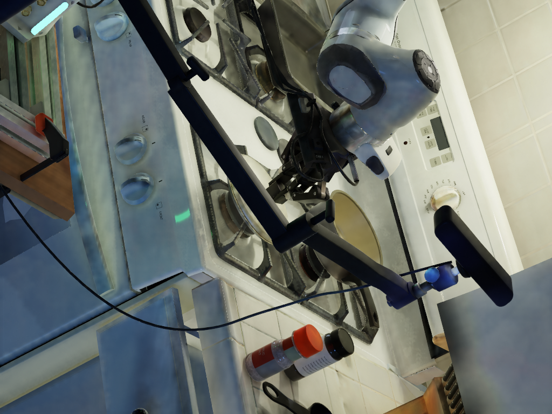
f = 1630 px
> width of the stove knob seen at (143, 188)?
0.05m.
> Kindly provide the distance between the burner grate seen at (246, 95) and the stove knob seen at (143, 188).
0.40m.
